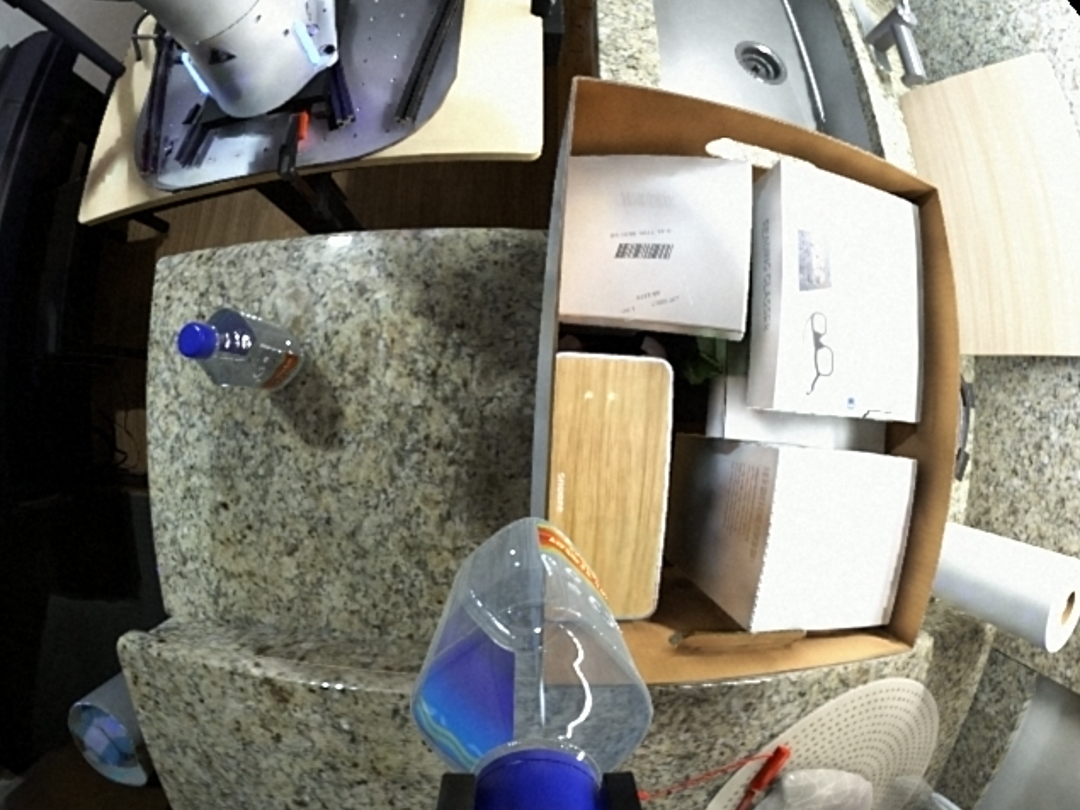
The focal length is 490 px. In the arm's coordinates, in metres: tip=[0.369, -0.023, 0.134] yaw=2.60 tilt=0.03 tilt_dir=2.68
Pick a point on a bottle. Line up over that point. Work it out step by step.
Bottle: at (495, 669)
Spot straight below the gripper: (524, 655)
Error right in the picture: about -0.009 m
Error up in the picture: about 0.023 m, after correcting for the viewing angle (in raw pixels, the point is below the landing spot)
Picture right, in the arm's axes = (cos(yaw), sin(yaw)) = (cos(2.60), sin(2.60)) = (-0.857, 0.516)
Picture up, in the arm's axes = (-sin(yaw), cos(yaw)) = (-0.516, -0.857)
Move = error right * picture right + error up * picture up = -0.009 * (-0.857, 0.516) + 0.023 * (-0.516, -0.857) = (-0.004, -0.024) m
Target = tip + move = (0.369, -0.023) + (-0.004, -0.024) = (0.365, -0.047) m
Distance to move = sqrt((-0.004)^2 + (-0.024)^2) = 0.024 m
Lined up before the move (within 0.02 m)? 0.024 >= 0.02, so no
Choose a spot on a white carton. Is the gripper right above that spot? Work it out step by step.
White carton: at (844, 259)
Spot straight below the gripper: (524, 655)
Error right in the picture: about 0.248 m
Error up in the picture: about 0.208 m
Picture right, in the arm's axes = (cos(yaw), sin(yaw)) = (cos(2.60), sin(2.60)) = (-0.857, 0.516)
Picture up, in the arm's axes = (-sin(yaw), cos(yaw)) = (-0.516, -0.857)
Move = error right * picture right + error up * picture up = 0.248 * (-0.857, 0.516) + 0.208 * (-0.516, -0.857) = (-0.320, -0.050) m
Target = tip + move = (0.369, -0.023) + (-0.320, -0.050) = (0.049, -0.073) m
Distance to move = sqrt((-0.320)^2 + (-0.050)^2) = 0.324 m
Lined up (within 0.02 m)? 0.324 >= 0.02, so no
